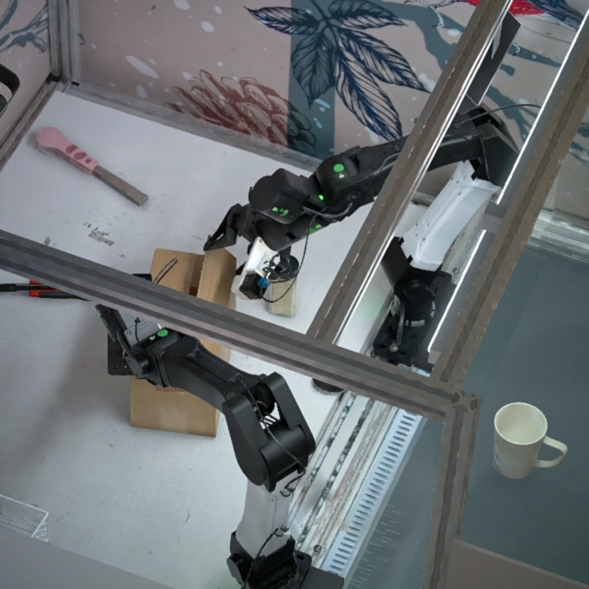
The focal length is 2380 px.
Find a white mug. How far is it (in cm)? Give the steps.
Location: (520, 459)
Edges: (498, 411), (538, 467)
Size in the image = sqrt((538 - 498)^2 + (467 - 411)^2) = 69 px
Real size: about 11.1 cm
Depth = focal length * real size / size in the image = 2380 * 11.1 / 69 = 382.9 cm
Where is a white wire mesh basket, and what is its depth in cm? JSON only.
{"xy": [38, 527], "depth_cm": 311.3}
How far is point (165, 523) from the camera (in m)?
3.569
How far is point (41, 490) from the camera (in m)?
3.599
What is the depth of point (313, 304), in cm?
386.5
